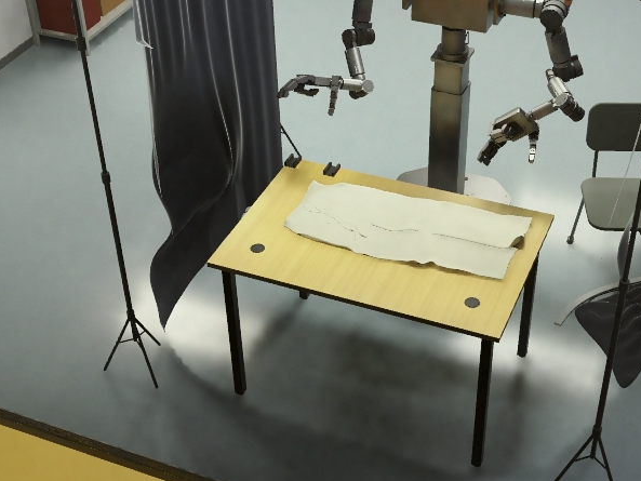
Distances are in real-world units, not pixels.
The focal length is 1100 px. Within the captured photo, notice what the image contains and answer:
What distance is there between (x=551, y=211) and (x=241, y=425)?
2.131 meters

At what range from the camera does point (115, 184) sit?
19.925 ft

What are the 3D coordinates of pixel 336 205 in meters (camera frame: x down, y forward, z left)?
(-0.144, 4.555, -0.067)

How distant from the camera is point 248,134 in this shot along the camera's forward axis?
5522 millimetres

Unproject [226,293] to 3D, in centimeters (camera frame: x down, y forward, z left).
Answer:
(21.3, 441.6, 37.9)

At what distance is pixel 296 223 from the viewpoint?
4465 millimetres

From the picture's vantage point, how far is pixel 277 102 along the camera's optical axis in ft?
19.055

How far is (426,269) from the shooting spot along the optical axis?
4220 millimetres

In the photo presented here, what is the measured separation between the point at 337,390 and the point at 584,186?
151.9 cm

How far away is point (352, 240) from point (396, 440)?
86.7cm

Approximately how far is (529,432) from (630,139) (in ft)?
4.859

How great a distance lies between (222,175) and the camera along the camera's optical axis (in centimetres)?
508.0

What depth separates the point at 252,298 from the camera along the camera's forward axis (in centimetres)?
527.5

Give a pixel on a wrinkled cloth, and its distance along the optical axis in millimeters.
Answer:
(456,244), 4329 millimeters

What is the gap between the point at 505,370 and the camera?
484.5cm

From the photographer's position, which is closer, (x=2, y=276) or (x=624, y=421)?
(x=624, y=421)

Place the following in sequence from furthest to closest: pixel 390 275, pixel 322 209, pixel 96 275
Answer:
pixel 96 275, pixel 322 209, pixel 390 275
